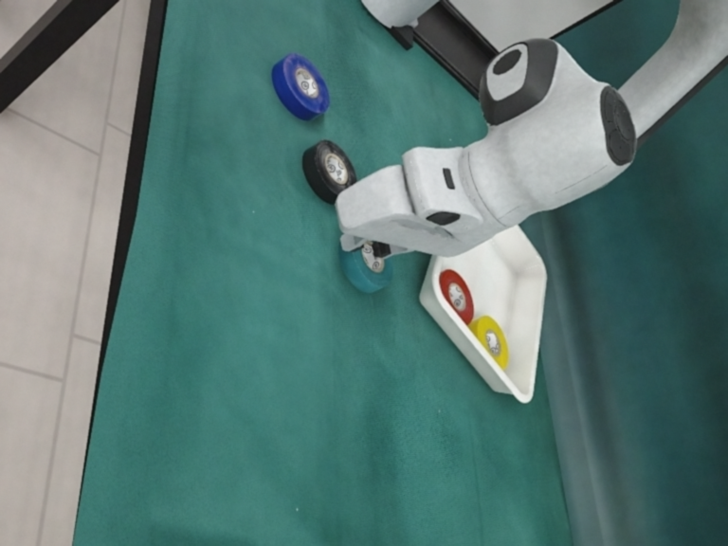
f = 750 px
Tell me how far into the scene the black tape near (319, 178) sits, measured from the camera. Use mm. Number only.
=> 810
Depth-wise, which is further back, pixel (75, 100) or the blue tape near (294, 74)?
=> pixel (75, 100)
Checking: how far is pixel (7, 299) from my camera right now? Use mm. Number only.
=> 1298
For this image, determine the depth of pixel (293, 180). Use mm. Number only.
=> 801
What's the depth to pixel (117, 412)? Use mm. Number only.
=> 538
